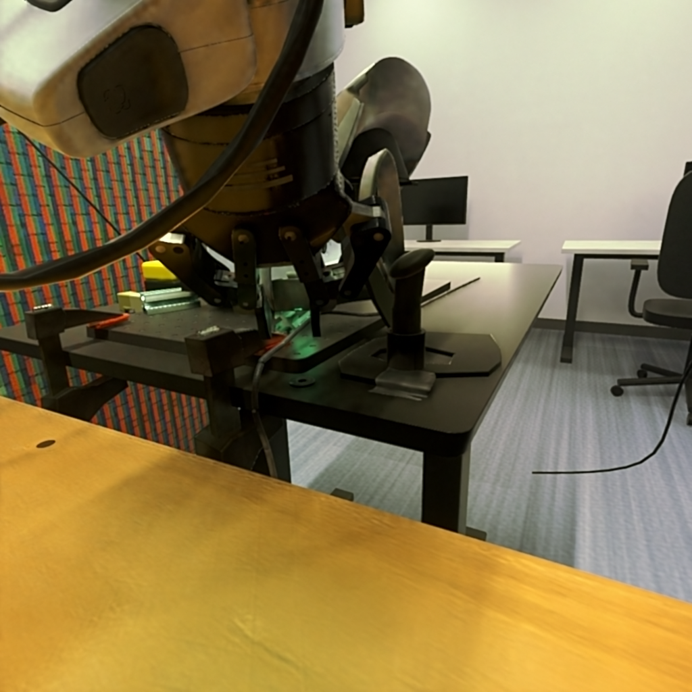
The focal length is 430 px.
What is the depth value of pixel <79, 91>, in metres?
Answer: Approx. 0.113 meters
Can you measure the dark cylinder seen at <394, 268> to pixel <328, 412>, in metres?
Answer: Approx. 0.115 meters
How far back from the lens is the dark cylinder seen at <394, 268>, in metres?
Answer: Approx. 0.315 meters
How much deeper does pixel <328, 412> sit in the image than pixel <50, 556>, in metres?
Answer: Approx. 0.154 meters
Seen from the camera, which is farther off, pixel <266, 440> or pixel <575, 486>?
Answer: Pixel <575, 486>
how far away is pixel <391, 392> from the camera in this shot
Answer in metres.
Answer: Approx. 0.323 meters
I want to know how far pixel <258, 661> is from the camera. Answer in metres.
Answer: Approx. 0.113 meters
